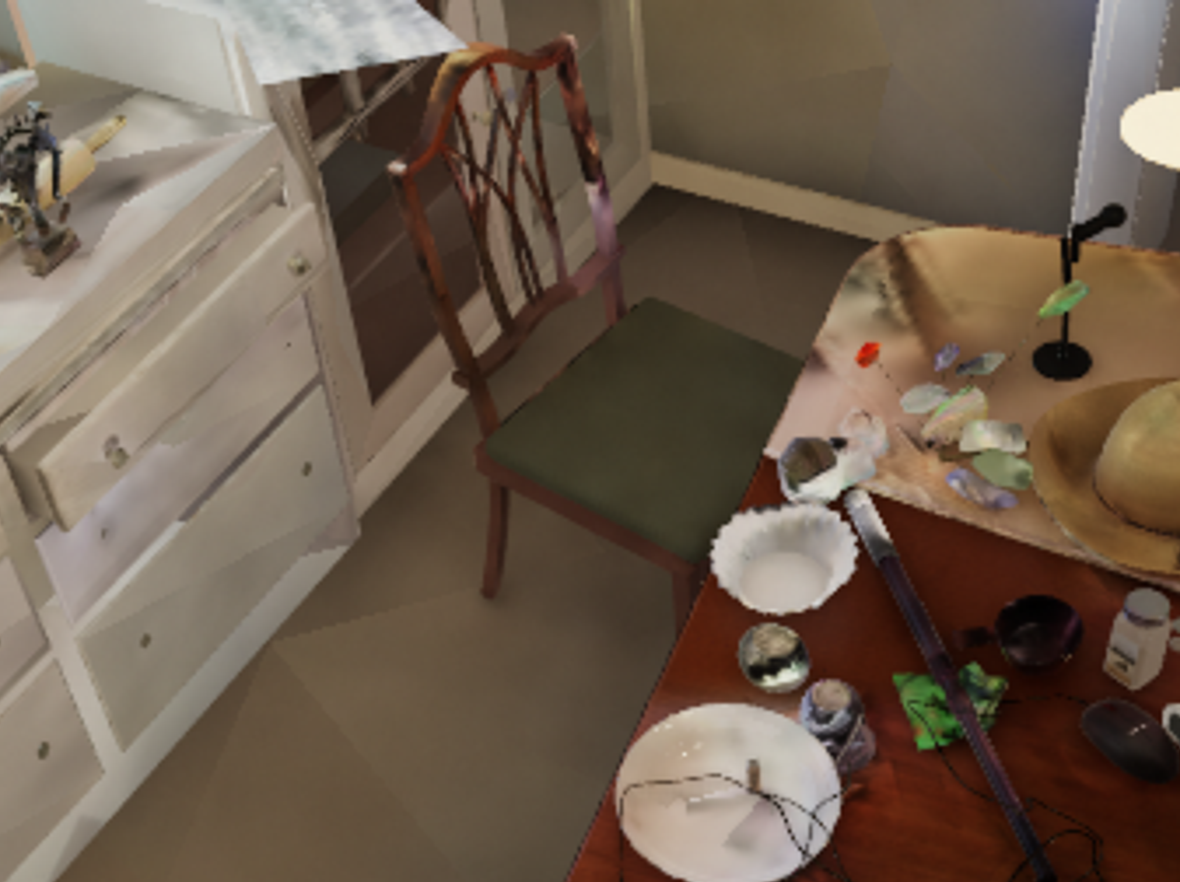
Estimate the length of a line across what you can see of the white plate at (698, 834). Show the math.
Real span ≈ 22.0 cm
Edge pixels: (617, 796), (840, 796)
Apparent span = 840 − 617 = 223 px
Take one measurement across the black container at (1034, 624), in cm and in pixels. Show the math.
Real span ≈ 7.5 cm
Edge pixels: (1007, 660), (1034, 595)
Apparent span = √((1034 − 1007)² + (660 − 595)²) = 70 px
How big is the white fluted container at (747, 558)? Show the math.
Real span ≈ 15.8 cm
Edge pixels: (710, 556), (856, 556)
Apparent span = 856 − 710 = 146 px
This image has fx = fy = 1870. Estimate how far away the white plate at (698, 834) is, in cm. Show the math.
Depth = focal length × real span / apparent span = 1870 × 22.0 / 223 = 184.5 cm
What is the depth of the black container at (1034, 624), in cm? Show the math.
Depth = focal length × real span / apparent span = 1870 × 7.5 / 70 = 200.4 cm
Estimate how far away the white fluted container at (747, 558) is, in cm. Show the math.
Depth = focal length × real span / apparent span = 1870 × 15.8 / 146 = 202.4 cm
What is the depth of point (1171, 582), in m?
2.012
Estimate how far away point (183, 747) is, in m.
3.077
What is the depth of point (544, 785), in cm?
291.5
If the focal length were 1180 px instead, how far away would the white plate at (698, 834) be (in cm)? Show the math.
Depth = focal length × real span / apparent span = 1180 × 22.0 / 223 = 116.4 cm
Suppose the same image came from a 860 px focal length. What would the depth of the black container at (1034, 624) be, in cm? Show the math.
Depth = focal length × real span / apparent span = 860 × 7.5 / 70 = 92.1 cm
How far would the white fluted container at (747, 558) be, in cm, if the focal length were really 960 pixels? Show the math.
Depth = focal length × real span / apparent span = 960 × 15.8 / 146 = 103.9 cm
